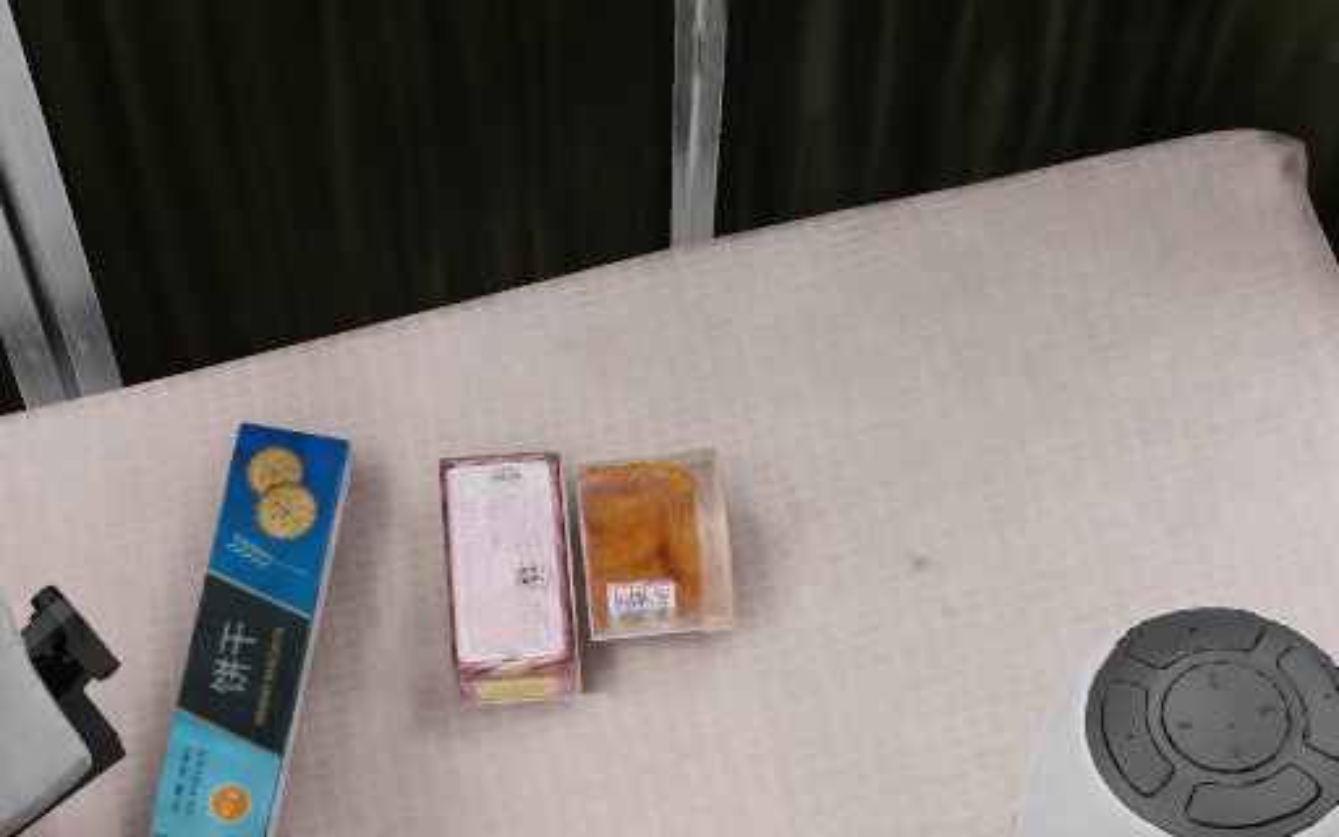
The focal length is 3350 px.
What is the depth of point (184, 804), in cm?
144.3
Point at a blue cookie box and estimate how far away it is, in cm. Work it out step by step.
Location: (234, 647)
Endpoints: (193, 626), (313, 651)
Size in pixels = √((313 - 193)² + (651 - 626)²) = 123 px
Real size ≈ 5.4 cm
Depth = focal length · real size / size in pixels = 3350 · 5.4 / 123 = 147.1 cm
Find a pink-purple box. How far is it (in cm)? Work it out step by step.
Location: (487, 566)
Endpoints: (499, 455), (518, 700)
Size in pixels = √((518 - 499)² + (700 - 455)²) = 246 px
Real size ≈ 11.1 cm
Depth = focal length · real size / size in pixels = 3350 · 11.1 / 246 = 151.2 cm
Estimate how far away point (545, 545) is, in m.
1.498
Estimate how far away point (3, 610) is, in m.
1.218
